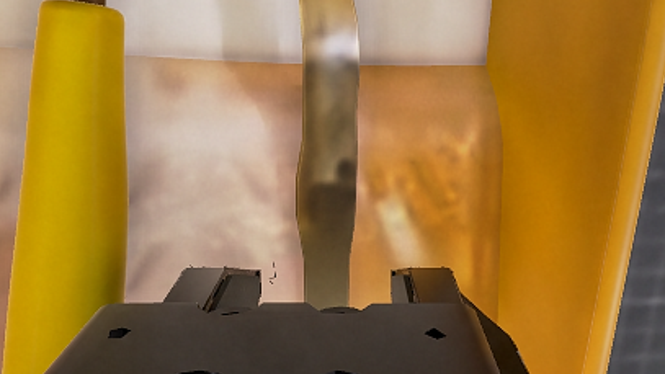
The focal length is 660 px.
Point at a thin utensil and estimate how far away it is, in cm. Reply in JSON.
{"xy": [330, 111], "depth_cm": 13.6}
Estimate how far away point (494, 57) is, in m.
0.15
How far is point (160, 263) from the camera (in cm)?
14.2
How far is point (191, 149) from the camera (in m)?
0.14
